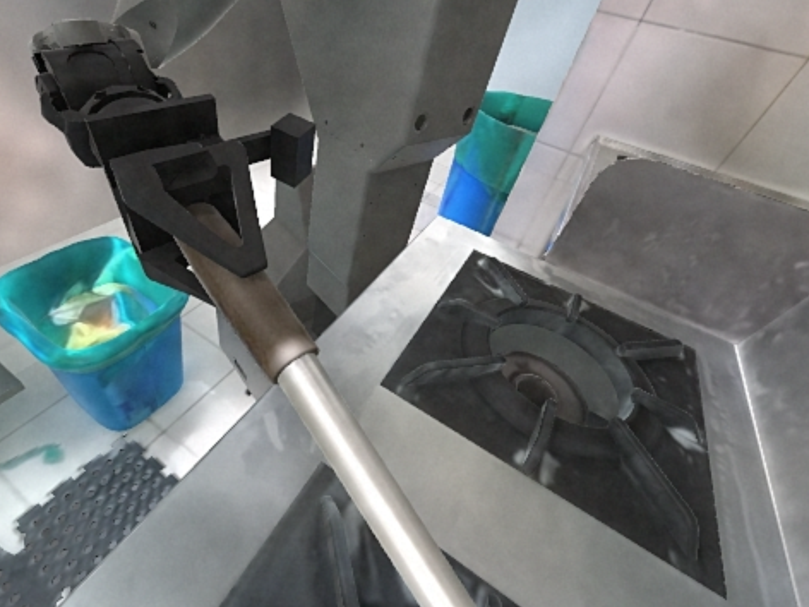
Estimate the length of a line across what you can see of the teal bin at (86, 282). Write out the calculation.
Actual size: about 49.5 cm
Opposite edges: (41, 257), (176, 392)
Size in pixels = sqrt((176 - 41)^2 + (392 - 257)^2) = 191 px
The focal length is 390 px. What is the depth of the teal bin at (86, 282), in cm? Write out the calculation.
Distance = focal length * actual size / size in pixels = 390 * 49.5 / 191 = 101.1 cm
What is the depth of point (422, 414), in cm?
37.1
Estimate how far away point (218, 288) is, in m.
0.19
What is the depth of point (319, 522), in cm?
28.9
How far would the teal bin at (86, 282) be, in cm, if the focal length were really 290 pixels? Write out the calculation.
Distance = focal length * actual size / size in pixels = 290 * 49.5 / 191 = 75.2 cm
